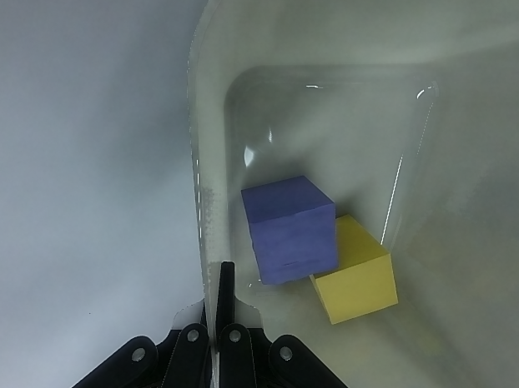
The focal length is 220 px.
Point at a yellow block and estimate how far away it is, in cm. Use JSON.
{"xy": [341, 301], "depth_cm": 18.0}
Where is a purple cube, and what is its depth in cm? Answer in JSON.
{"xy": [284, 209], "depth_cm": 15.3}
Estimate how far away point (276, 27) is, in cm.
8.3
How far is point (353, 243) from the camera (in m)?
0.185
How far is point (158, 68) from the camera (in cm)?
18.2
